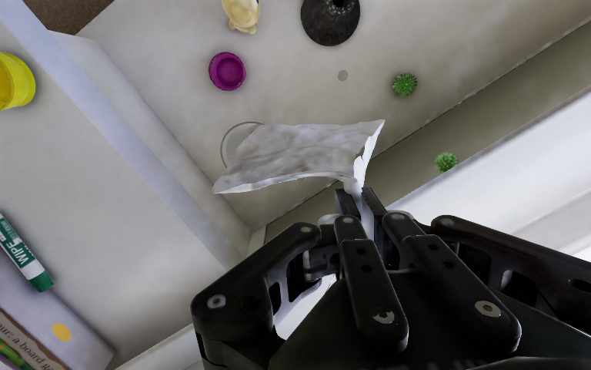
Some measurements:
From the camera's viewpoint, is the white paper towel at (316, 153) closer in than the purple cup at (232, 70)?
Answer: Yes.
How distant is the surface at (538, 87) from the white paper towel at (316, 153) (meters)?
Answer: 0.389
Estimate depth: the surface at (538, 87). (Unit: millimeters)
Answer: 410
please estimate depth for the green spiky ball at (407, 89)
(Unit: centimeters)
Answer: 49.4
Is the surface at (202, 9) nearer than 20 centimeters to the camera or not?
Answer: No.
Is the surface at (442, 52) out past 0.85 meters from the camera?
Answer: No.
